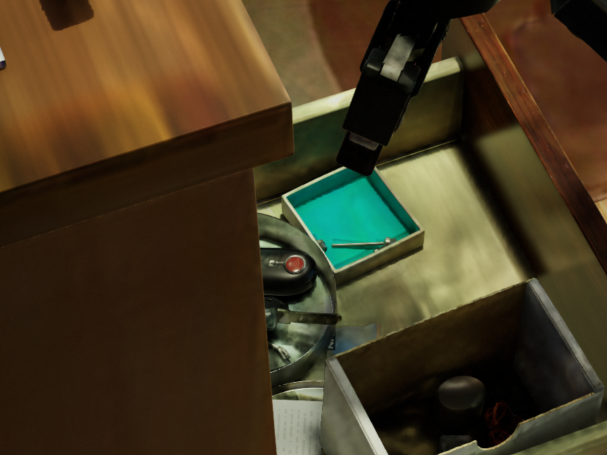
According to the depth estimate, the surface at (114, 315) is 0.8 metres from the camera.
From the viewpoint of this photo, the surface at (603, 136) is 2.6 metres away.
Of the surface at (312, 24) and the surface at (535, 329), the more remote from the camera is the surface at (312, 24).
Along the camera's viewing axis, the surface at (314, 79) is 2.7 metres out.
